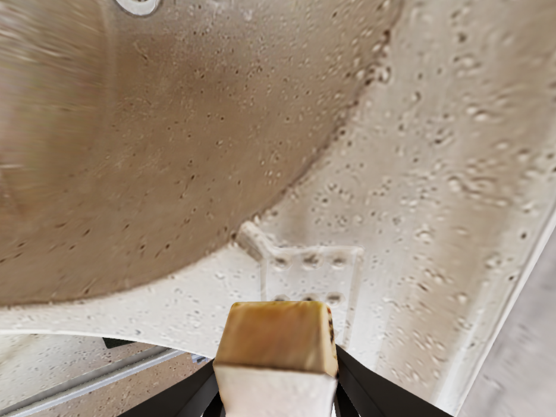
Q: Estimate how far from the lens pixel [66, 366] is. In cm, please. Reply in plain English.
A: From where the picture was taken, pixel [66, 366] is about 43.5 centimeters away.
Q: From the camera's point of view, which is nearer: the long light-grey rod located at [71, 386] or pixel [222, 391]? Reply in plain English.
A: Between pixel [222, 391] and the long light-grey rod located at [71, 386], the nearer to the camera turns out to be pixel [222, 391].
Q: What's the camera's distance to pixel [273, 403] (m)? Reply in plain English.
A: Looking through the camera, pixel [273, 403] is about 0.102 meters away.
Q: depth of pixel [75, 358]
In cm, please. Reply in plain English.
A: The camera sees pixel [75, 358] at a depth of 44.2 centimeters.
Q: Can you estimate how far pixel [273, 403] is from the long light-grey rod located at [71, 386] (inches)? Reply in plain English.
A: The long light-grey rod located at [71, 386] and pixel [273, 403] are 16.6 inches apart.
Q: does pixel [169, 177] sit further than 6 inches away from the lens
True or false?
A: True.
